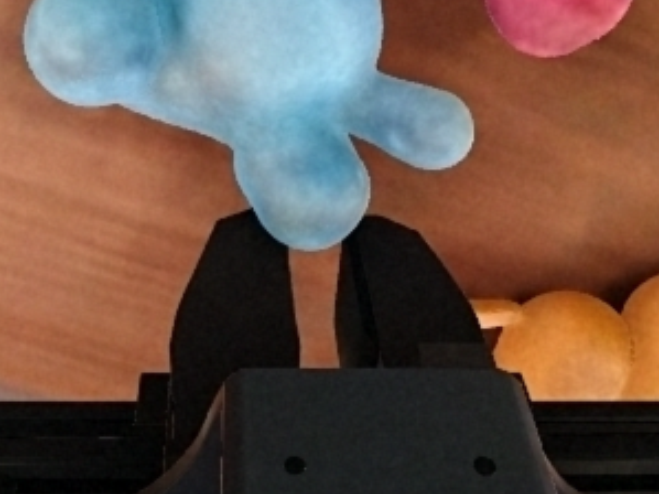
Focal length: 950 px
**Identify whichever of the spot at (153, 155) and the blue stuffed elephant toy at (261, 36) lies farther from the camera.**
The spot at (153, 155).

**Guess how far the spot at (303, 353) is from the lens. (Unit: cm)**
Approx. 20.0 centimetres.

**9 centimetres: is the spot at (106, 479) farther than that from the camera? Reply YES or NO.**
YES.

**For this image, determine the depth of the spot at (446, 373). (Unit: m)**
Approx. 0.092 metres.

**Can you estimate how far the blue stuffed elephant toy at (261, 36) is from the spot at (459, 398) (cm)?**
Approx. 5.8 centimetres.

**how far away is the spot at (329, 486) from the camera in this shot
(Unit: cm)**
Approx. 8.1 centimetres.

